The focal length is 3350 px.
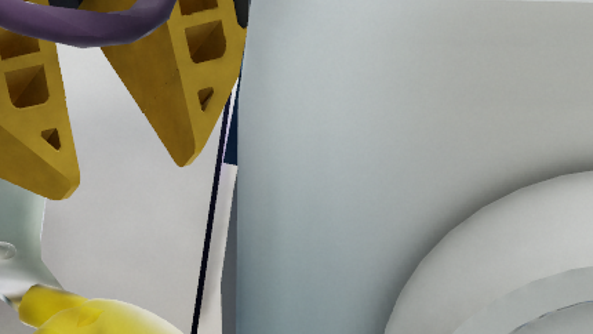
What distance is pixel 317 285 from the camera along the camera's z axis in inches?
20.67

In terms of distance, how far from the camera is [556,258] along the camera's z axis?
49.4cm

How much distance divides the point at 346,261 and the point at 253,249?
0.051 ft

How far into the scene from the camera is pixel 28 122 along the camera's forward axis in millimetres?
829

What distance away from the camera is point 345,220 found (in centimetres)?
51.9

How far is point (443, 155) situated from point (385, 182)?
10mm

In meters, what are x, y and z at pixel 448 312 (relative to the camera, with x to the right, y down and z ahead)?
(0.023, 0.022, 0.500)

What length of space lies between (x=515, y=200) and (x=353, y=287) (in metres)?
0.031

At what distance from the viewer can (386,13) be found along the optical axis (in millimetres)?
506

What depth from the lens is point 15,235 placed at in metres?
0.901

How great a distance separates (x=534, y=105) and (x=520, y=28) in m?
0.012

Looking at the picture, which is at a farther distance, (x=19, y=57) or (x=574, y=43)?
(x=19, y=57)

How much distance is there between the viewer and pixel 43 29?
62.6 cm

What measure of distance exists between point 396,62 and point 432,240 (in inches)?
1.21

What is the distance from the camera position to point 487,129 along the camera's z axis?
511mm

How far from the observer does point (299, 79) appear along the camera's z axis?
0.510m

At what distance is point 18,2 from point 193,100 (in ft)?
0.751

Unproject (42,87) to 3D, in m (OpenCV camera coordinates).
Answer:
(-0.063, -0.020, 0.834)

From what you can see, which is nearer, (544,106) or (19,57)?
(544,106)

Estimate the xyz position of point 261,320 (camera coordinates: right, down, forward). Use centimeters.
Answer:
(-0.6, 2.4, 53.2)
